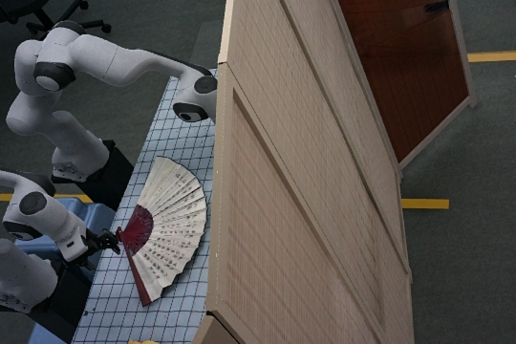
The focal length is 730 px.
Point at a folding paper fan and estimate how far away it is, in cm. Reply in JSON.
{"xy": [151, 266], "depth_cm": 224.6}
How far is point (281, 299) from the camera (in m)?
1.280
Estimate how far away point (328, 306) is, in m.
1.597
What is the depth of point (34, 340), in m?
2.819
